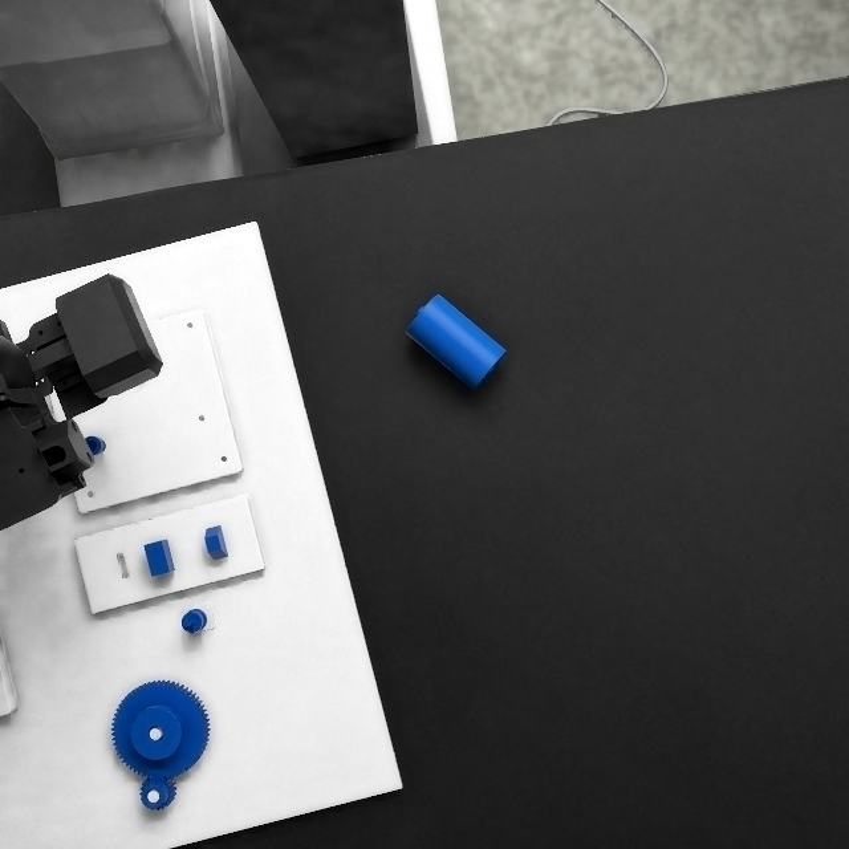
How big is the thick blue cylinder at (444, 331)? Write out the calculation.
Physical size ~ 6.0 cm
Edges: (418, 310), (491, 371)
Size in pixels = sqrt((491 - 418)**2 + (371 - 310)**2) = 95 px
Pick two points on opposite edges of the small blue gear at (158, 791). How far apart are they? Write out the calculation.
Physical size ~ 2.1 cm
Edges: (156, 808), (160, 776)
Size in pixels = sqrt((160 - 156)**2 + (808 - 776)**2) = 32 px
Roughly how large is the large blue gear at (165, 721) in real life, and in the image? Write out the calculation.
Physical size ~ 6.2 cm
Edges: (134, 769), (188, 687)
Size in pixels = sqrt((188 - 134)**2 + (769 - 687)**2) = 98 px
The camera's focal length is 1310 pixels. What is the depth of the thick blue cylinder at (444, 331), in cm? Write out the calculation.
Depth = focal length * physical size / size in pixels = 1310 * 6.0 / 95 = 82.7 cm
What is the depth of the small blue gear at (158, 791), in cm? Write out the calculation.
Depth = focal length * physical size / size in pixels = 1310 * 2.1 / 32 = 86.0 cm
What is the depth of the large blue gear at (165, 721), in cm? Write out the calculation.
Depth = focal length * physical size / size in pixels = 1310 * 6.2 / 98 = 82.9 cm
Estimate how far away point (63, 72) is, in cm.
117.7
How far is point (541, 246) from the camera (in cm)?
86.9
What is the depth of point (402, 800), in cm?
85.8
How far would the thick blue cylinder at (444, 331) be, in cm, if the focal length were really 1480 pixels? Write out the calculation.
Depth = focal length * physical size / size in pixels = 1480 * 6.0 / 95 = 93.5 cm
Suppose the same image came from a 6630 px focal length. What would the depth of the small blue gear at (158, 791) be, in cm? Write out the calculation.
Depth = focal length * physical size / size in pixels = 6630 * 2.1 / 32 = 435.1 cm
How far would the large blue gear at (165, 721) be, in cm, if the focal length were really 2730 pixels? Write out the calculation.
Depth = focal length * physical size / size in pixels = 2730 * 6.2 / 98 = 172.7 cm
